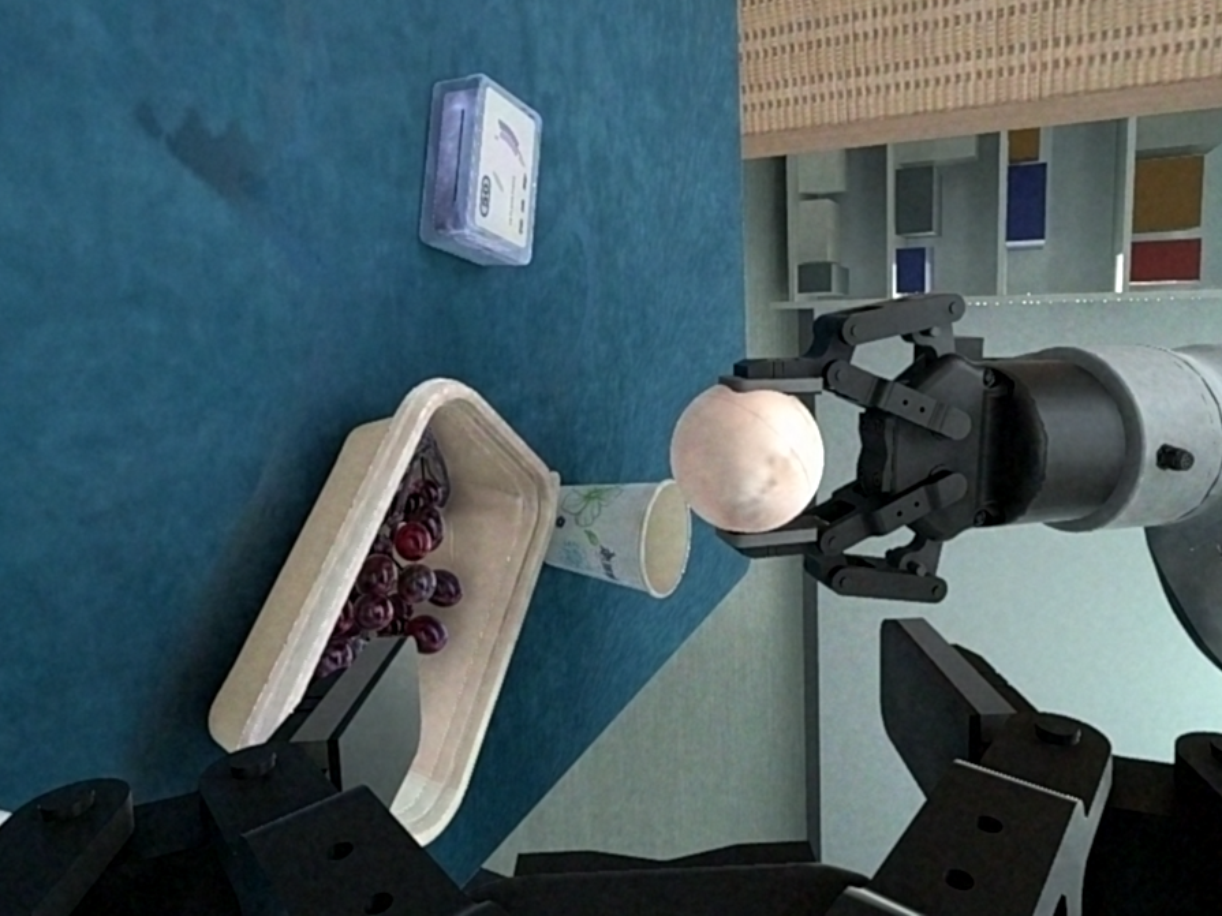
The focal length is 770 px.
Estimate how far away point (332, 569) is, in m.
0.28
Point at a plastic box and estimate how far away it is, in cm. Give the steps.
Position in the image: (484, 230)
Opposite edges: (473, 261), (489, 79)
Span in pixels = sqrt((489 - 473)^2 + (261 - 79)^2) = 183 px
Actual span: about 9.4 cm
Depth = focal length * actual span / span in pixels = 770 * 9.4 / 183 = 39.6 cm
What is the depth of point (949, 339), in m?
0.33
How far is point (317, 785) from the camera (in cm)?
9.1
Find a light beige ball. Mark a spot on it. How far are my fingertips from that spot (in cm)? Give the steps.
Where the fingertips would meet: at (649, 663), depth: about 14.8 cm
Light beige ball: at (757, 445), depth: about 28.7 cm
Ahead = object depth - fingertip depth = 28.7 - 14.8 = 13.9 cm
Right of the fingertips: about 4.1 cm
Down from the fingertips: about -3.2 cm
Straight-line distance = sqrt(ahead^2 + right^2 + down^2) = sqrt(13.9^2 + 4.1^2 + (-3.2)^2) = 14.8 cm
